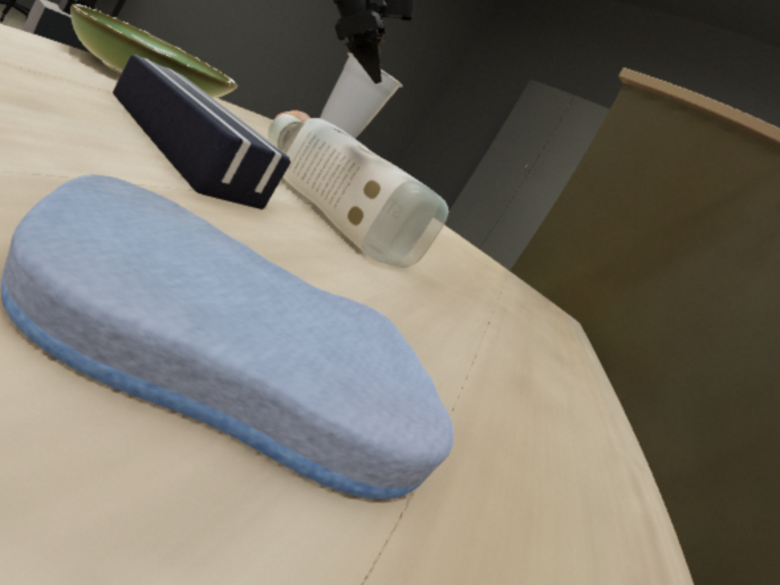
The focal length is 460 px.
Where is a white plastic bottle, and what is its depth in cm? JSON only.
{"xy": [353, 206], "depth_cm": 29.6}
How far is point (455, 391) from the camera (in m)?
0.178
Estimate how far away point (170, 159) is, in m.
0.241
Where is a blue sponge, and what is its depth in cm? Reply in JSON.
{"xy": [92, 250], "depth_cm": 9.1}
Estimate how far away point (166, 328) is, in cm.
8.3
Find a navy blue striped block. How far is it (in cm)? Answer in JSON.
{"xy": [194, 122], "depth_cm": 23.2}
